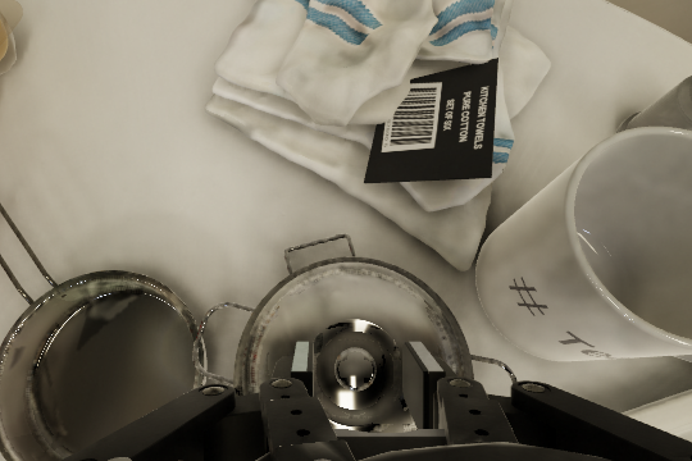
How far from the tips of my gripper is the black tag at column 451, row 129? Around 4.8 inches to the black tag at column 451, row 129.
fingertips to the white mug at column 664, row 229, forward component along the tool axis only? 1.4 inches ahead.
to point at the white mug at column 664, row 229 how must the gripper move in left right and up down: Go 5.7 inches to the right and 2.0 inches up.
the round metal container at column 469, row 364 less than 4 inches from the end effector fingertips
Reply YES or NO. YES
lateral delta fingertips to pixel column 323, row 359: Something like 0.5 inches to the left.
